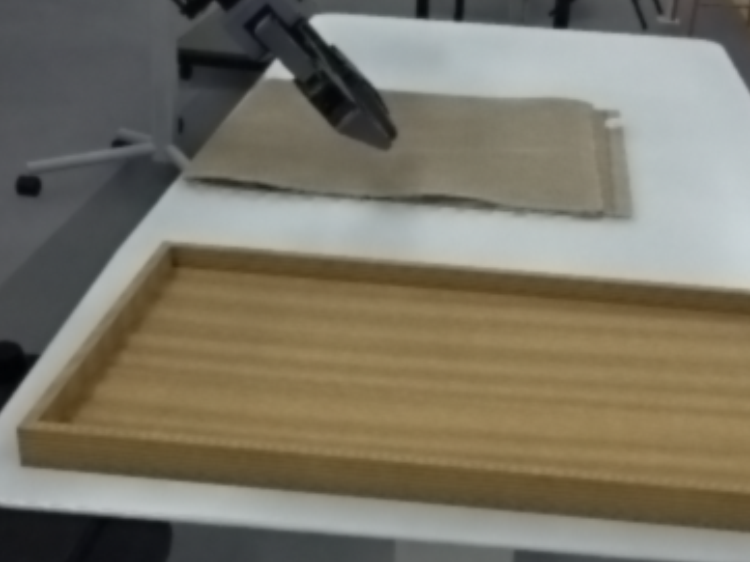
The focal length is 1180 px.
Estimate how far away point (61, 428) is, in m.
0.640
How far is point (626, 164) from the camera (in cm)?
115.3
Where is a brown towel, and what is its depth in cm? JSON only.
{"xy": [531, 162], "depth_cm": 113.2}
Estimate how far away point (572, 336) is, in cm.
81.0
